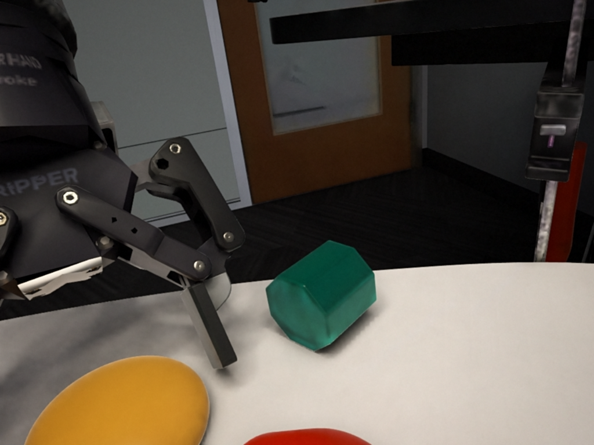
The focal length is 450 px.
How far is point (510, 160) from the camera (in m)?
1.82
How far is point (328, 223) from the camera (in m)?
1.93
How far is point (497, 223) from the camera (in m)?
1.76
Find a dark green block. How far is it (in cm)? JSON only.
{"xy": [327, 298], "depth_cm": 20.1}
